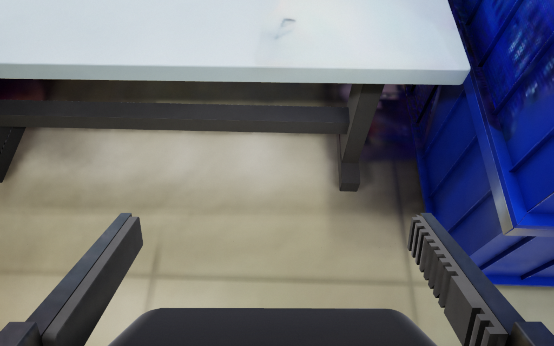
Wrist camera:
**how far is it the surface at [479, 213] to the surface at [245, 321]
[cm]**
70.6 centimeters

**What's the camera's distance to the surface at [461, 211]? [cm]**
71.4 centimeters

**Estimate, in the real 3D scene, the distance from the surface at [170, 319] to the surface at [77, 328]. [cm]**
7.8 centimeters

